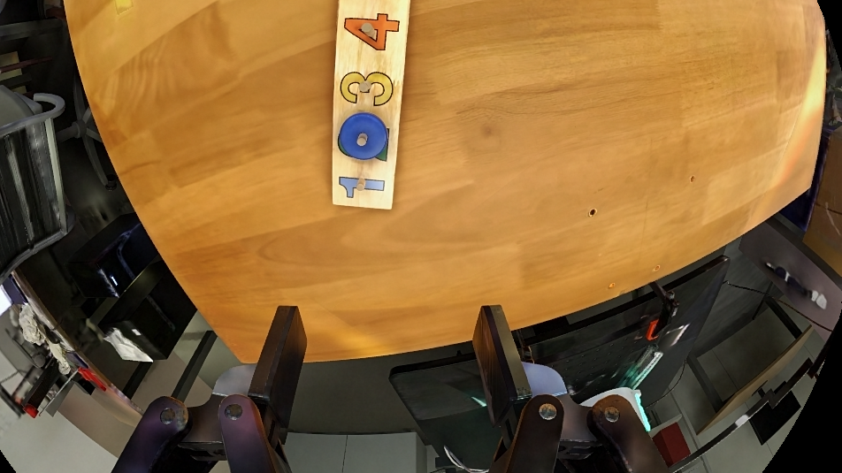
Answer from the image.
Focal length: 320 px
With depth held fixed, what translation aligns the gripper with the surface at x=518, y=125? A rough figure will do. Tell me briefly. Shift 4 in right and 1 in up.
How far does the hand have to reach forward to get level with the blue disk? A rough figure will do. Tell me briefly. 6 in ahead.
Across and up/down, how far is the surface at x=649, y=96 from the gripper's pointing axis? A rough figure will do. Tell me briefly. Move 10 in right and 3 in up.
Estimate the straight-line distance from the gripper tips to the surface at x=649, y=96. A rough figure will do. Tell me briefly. Something like 12 in.
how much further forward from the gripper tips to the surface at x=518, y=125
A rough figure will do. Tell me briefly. About 7 in along the axis.
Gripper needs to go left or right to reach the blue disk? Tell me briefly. For the blue disk, it's left.
